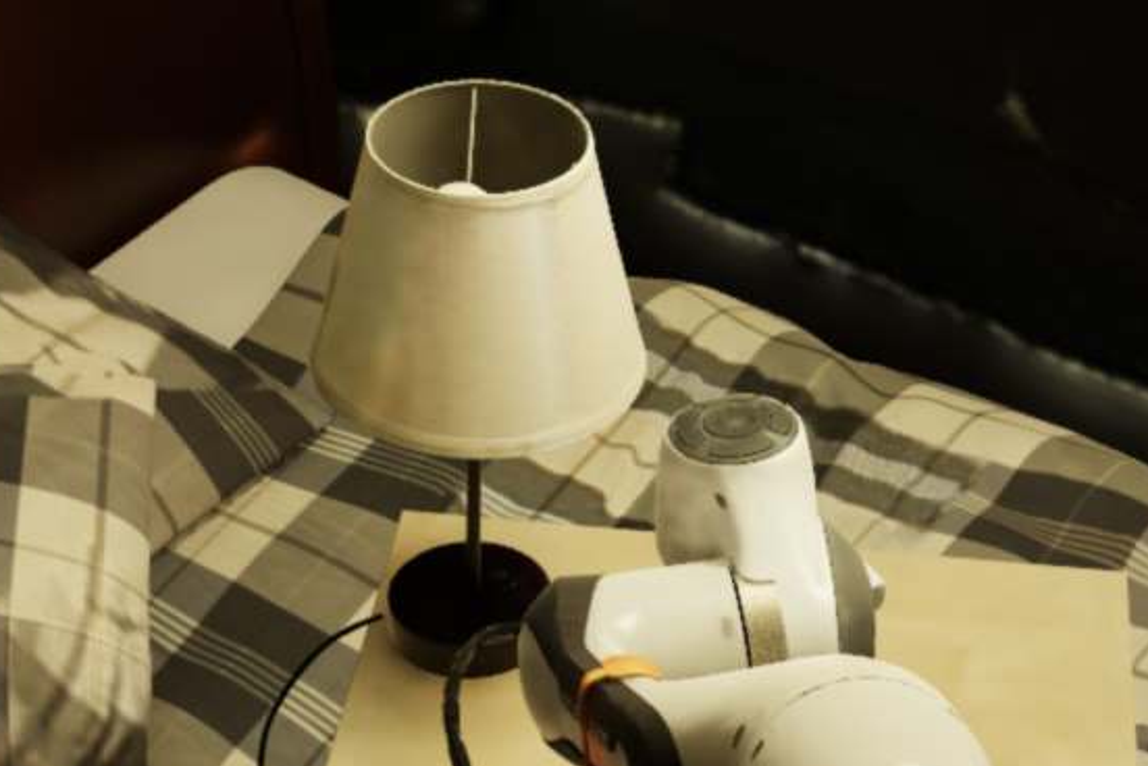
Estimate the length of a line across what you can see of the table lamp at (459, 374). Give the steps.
Physical size ≈ 20.9 cm
Endpoints: (330, 406), (639, 331)
Apparent size = √((639 − 330)² + (406 − 331)²) = 318 px
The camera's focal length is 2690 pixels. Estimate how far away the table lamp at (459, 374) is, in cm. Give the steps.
Distance from the camera = focal length × physical size / apparent size = 2690 × 20.9 / 318 = 176.8 cm
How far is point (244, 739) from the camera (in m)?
2.45
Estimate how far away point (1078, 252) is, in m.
3.29
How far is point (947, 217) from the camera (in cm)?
337.3
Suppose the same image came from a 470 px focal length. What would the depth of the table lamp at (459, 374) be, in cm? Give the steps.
Distance from the camera = focal length × physical size / apparent size = 470 × 20.9 / 318 = 30.9 cm
